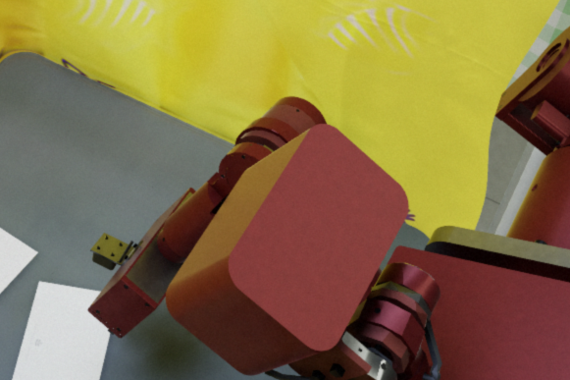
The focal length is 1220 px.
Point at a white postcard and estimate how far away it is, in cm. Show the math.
Pixel: (74, 343)
Edge pixels: (23, 336), (104, 355)
Size in the image = √((104 - 23)² + (355 - 336)²) = 83 px
Physical size ≈ 9.2 cm
Distance from the camera = focal length · physical size / size in the image = 1220 · 9.2 / 83 = 135.2 cm
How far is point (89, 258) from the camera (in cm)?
140.2
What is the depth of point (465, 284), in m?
0.791
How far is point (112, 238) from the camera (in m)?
1.208
